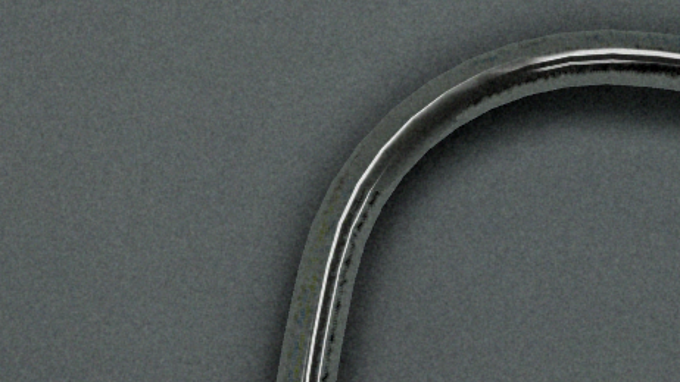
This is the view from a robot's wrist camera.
- point (568, 27) camera depth: 0.149 metres.
- further back: point (152, 12) or point (283, 363): Point (152, 12).
- d(point (529, 171), point (343, 171)): 0.018 metres.
